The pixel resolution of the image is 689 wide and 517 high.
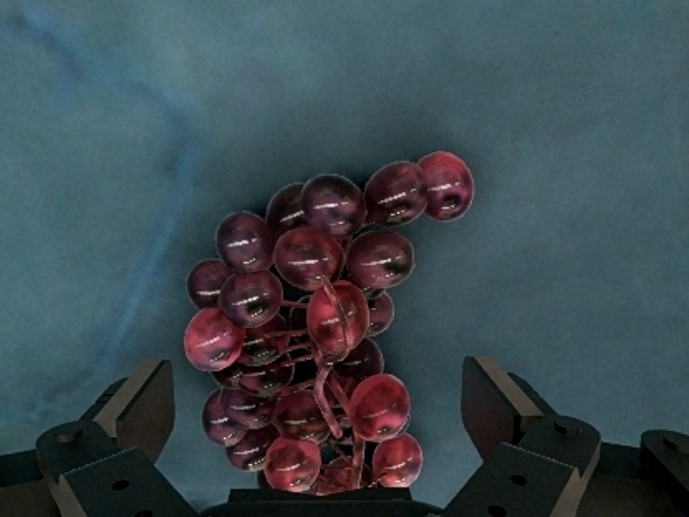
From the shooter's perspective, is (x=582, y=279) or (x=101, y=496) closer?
(x=101, y=496)

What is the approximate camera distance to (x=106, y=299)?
161mm

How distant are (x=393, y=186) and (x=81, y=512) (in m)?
0.099

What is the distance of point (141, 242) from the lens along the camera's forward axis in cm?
15.5

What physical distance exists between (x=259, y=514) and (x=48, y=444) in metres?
0.047

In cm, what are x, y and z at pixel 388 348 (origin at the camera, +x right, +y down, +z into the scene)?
(1.5, 3.1, 17.6)

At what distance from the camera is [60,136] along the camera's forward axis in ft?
0.460

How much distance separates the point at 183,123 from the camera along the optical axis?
14.1cm

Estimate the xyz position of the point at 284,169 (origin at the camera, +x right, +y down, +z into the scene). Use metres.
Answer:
(-0.019, -0.027, 0.148)

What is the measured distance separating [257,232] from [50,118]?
0.069m

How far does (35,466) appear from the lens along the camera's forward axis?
0.313 ft

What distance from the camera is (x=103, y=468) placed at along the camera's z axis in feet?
0.260

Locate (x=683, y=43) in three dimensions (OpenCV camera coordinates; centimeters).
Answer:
(9.3, -6.0, 14.2)

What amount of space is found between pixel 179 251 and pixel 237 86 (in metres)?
0.055

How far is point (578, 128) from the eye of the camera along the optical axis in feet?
0.490

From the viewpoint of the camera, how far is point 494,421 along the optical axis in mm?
123

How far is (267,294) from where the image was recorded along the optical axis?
0.139m

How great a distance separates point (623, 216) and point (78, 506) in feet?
0.535
